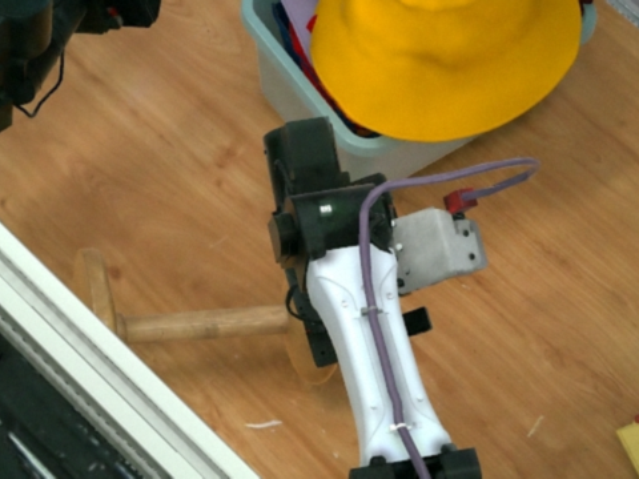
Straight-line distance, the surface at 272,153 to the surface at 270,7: 0.44 metres.
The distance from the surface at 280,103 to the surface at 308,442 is 0.35 metres.
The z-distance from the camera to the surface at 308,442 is 2.18 metres.
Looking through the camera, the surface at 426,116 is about 2.16 metres away.
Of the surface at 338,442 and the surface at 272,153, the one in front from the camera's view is the surface at 272,153.
